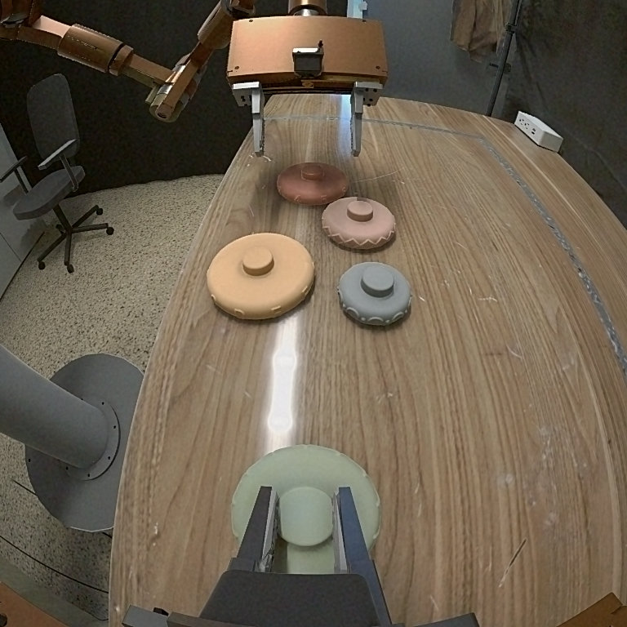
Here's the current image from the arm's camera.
The real width of the pink ring at (359,224) is roughly 7.4 cm.
The range from the camera to the pink ring at (359,224) is 28.6 cm.
The breadth of the blue gray ring at (375,285) is about 6.0 cm.
